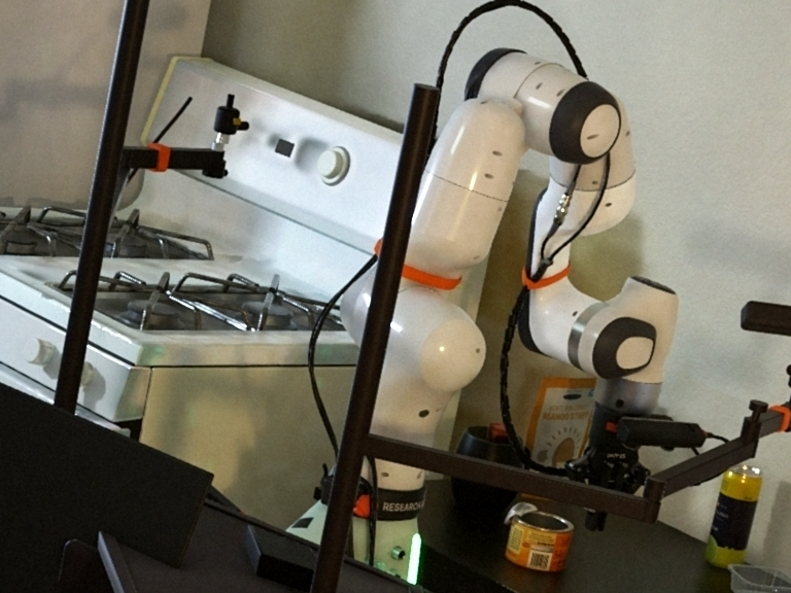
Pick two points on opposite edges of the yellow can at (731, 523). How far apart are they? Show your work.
True span ≈ 15.4 cm
Endpoints: (721, 569), (746, 465)
Apparent span = √((746 - 721)² + (569 - 465)²) = 107 px
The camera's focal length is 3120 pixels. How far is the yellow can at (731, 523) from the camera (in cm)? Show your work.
Depth = focal length · true span / apparent span = 3120 · 15.4 / 107 = 449.0 cm
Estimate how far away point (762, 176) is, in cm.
451.7
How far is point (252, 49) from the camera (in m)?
5.303
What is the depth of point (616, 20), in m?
4.711
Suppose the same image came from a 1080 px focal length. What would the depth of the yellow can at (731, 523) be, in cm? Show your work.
Depth = focal length · true span / apparent span = 1080 · 15.4 / 107 = 155.4 cm
